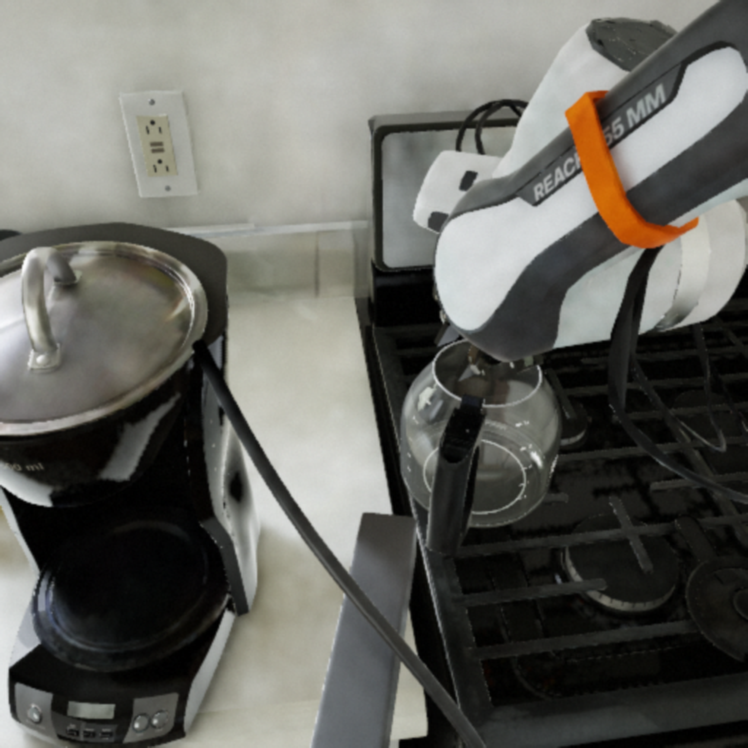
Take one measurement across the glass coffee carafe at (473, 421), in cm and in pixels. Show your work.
Real size ~ 17.6 cm
Endpoints: (448, 346), (509, 524)
Size in pixels = sqrt((509 - 448)**2 + (524 - 346)**2) = 188 px
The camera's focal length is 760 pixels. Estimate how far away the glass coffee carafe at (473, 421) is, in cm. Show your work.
Distance = focal length * real size / size in pixels = 760 * 17.6 / 188 = 71.1 cm
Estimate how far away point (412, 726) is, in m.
0.618
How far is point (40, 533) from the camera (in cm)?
65.2
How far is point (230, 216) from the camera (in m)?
1.023
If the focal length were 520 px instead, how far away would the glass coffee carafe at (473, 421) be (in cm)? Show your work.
Distance = focal length * real size / size in pixels = 520 * 17.6 / 188 = 48.7 cm
